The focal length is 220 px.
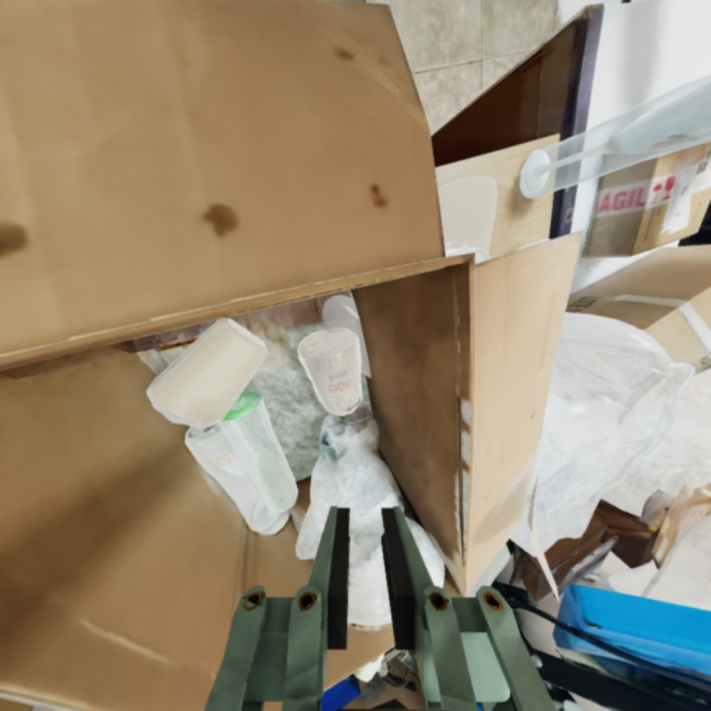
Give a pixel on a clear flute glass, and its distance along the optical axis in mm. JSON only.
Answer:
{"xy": [663, 124], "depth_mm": 230}

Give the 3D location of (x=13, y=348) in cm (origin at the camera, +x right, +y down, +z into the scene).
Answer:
(-10.2, -0.2, 6.6)

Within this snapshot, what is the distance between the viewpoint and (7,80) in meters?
0.068

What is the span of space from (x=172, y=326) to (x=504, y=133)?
26.19 inches

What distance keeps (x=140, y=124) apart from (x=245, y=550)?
49.0cm

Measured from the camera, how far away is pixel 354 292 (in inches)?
12.03

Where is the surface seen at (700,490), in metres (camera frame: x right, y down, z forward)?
(0.917, 0.358, 0.586)

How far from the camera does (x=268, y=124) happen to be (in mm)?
85

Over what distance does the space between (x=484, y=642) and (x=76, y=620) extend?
23.4cm

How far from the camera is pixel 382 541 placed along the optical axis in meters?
0.132

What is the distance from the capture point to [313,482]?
297 mm

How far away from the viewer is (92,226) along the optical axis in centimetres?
7.1

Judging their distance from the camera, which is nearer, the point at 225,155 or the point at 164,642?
the point at 225,155

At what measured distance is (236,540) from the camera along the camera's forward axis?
338mm

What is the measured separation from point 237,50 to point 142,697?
38.0cm

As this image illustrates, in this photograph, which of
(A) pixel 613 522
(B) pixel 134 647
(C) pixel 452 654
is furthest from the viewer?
(A) pixel 613 522

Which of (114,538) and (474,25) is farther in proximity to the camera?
(474,25)

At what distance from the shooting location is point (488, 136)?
464 millimetres
